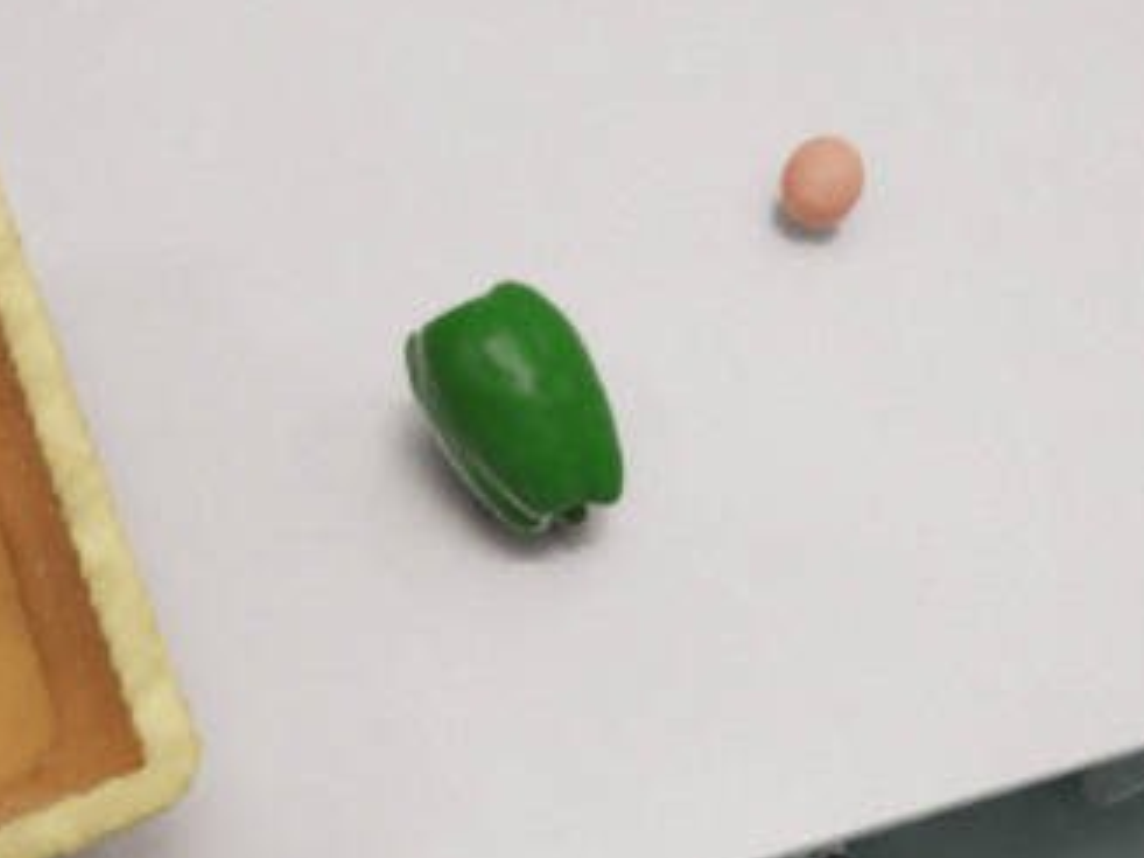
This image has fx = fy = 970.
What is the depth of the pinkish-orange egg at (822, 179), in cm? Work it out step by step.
Real size ≈ 5.4 cm
Opposite edges: (822, 136), (822, 226)
Size in the image = 226 − 136 = 90 px
Distance = focal length × real size / size in the image = 970 × 5.4 / 90 = 58.2 cm
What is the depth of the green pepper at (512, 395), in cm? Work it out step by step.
Real size ≈ 11.5 cm
Opposite edges: (461, 305), (585, 521)
Size in the image = √((585 − 461)² + (521 − 305)²) = 249 px
Distance = focal length × real size / size in the image = 970 × 11.5 / 249 = 44.8 cm
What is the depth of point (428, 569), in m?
0.45
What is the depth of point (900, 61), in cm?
76.1
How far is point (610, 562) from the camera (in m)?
0.47
